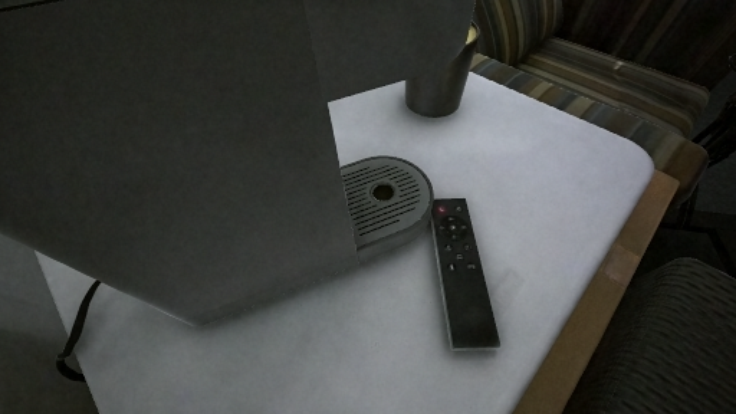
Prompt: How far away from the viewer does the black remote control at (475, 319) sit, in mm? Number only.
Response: 260

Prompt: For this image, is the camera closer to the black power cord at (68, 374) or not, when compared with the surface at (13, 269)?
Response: yes

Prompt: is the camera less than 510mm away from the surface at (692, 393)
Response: yes

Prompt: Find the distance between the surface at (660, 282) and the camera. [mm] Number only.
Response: 366

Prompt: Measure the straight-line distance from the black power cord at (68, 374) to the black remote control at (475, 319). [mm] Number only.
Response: 394

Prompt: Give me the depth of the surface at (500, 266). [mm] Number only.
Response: 302

